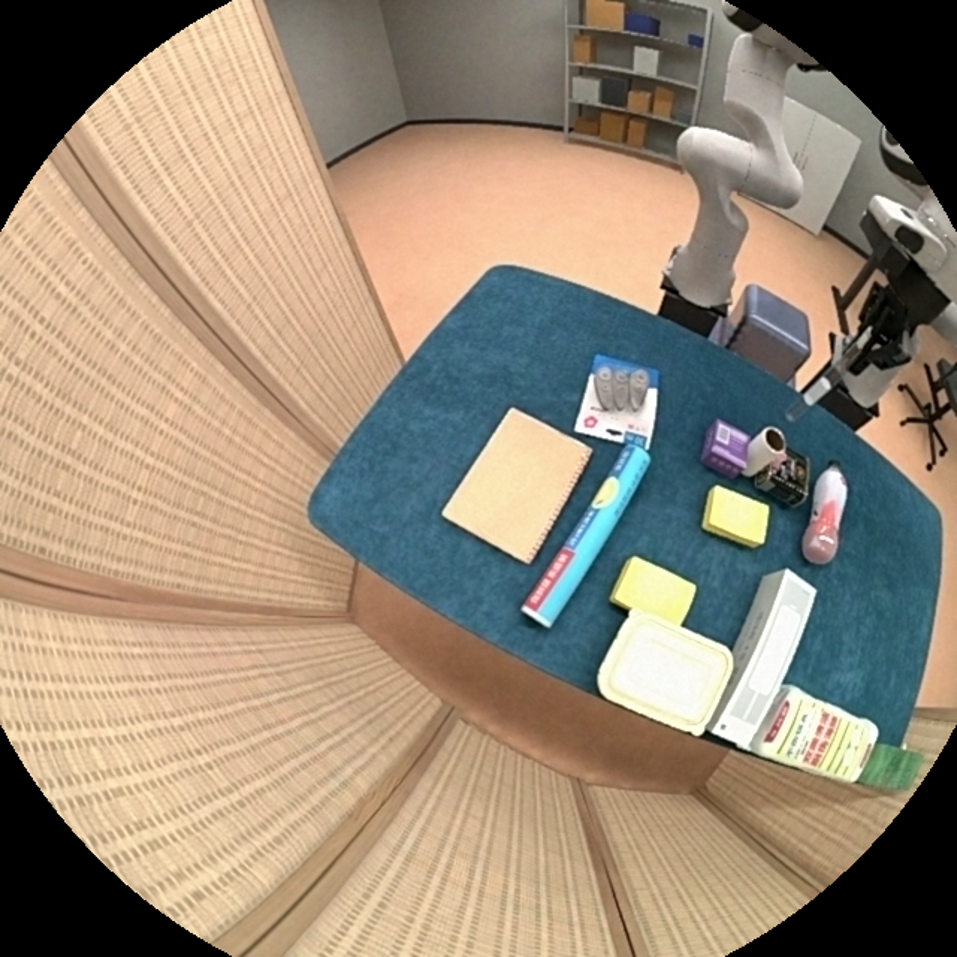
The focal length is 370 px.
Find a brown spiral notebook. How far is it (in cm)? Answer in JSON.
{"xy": [519, 477], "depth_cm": 56.2}
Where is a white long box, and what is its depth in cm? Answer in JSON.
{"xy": [772, 643], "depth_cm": 37.3}
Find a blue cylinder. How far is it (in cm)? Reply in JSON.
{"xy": [573, 565], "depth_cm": 47.3}
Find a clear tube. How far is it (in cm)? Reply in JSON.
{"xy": [802, 402], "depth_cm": 37.0}
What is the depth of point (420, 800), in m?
0.510
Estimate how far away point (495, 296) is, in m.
0.726
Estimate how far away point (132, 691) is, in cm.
26.7
